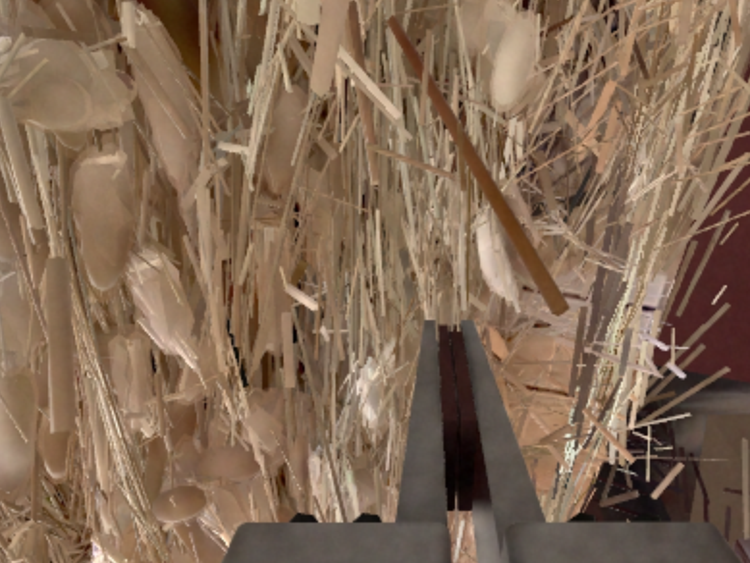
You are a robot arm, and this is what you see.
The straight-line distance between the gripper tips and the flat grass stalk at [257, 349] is 6 cm.
